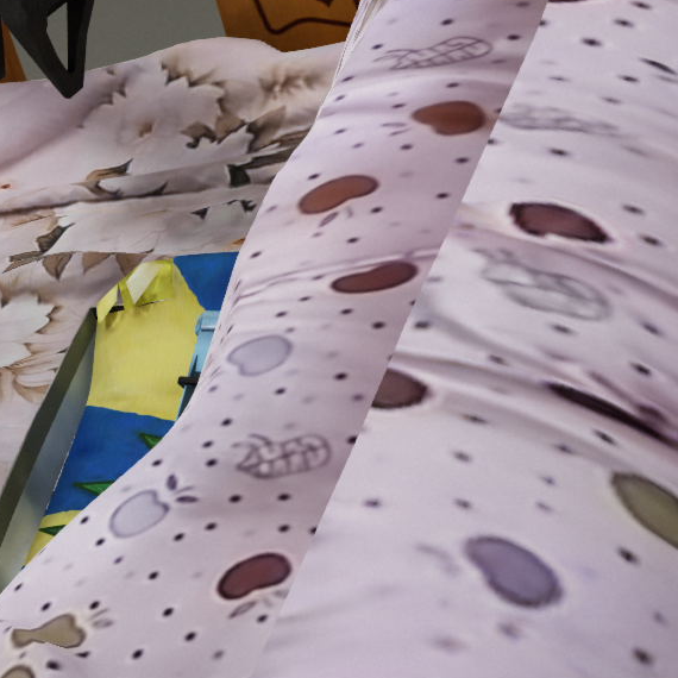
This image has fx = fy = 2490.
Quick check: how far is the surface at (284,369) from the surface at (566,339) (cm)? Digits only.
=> 9.0
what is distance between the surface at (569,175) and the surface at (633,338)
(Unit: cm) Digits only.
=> 7.4
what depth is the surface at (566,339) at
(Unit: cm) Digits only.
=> 79.8
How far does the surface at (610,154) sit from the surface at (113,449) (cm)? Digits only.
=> 59.9
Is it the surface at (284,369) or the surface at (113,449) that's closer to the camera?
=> surface at (284,369)
